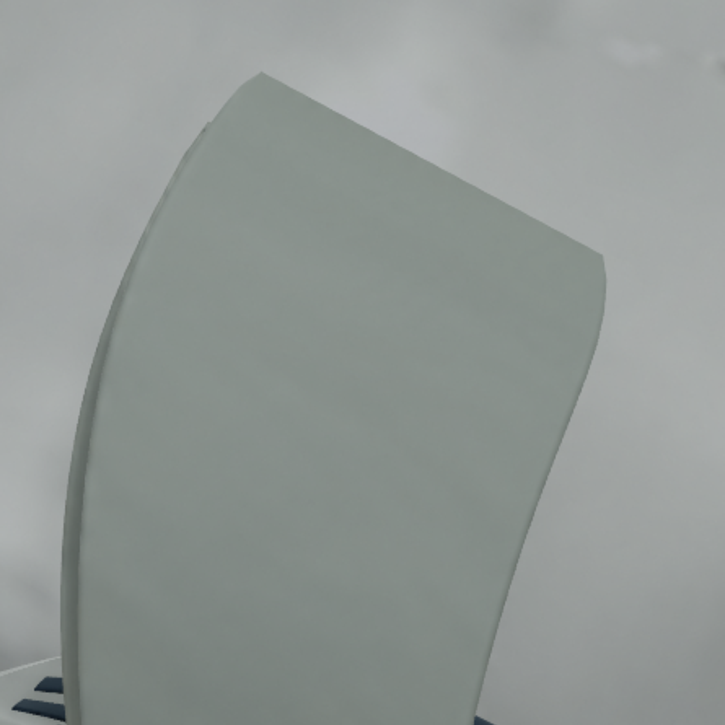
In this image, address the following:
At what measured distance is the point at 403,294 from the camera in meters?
0.09

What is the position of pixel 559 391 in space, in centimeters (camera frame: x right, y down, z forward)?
(1.9, 0.3, 8.6)

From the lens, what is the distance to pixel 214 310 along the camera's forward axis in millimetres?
81

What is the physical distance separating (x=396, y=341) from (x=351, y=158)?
0.88 inches

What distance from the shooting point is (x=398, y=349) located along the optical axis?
0.08 meters

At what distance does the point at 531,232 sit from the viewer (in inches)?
3.86

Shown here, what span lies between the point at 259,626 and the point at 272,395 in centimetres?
2.2

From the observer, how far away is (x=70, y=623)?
93mm

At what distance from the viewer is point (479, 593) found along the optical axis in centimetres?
8.0

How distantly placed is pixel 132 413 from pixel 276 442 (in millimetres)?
14

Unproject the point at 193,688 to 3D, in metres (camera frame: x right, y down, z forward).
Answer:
(-0.016, 0.032, 0.078)

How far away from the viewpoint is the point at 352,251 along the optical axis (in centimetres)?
8.6

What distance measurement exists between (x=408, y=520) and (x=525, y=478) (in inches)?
0.47

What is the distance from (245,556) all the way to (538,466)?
0.03 meters

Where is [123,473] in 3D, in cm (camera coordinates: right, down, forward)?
(-2.3, 1.0, 7.8)

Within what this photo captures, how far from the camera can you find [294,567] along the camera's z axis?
7.8 centimetres

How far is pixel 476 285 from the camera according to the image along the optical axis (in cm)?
8.9
